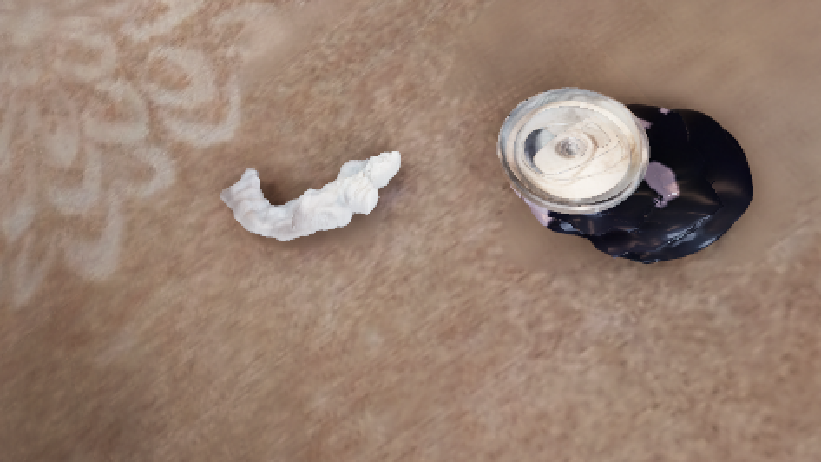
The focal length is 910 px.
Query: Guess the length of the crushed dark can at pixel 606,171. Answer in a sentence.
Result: Along its longest axis, the crushed dark can at pixel 606,171 measures 95mm.
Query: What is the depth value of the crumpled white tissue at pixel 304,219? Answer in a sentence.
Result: The photo places the crumpled white tissue at pixel 304,219 at a depth of 411mm.
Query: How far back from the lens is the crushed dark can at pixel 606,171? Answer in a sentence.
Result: The distance from the camera to the crushed dark can at pixel 606,171 comes out to 335mm.
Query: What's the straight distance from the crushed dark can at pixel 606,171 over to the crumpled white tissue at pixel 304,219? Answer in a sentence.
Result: As the crow flies, the crushed dark can at pixel 606,171 to the crumpled white tissue at pixel 304,219 is 141mm.
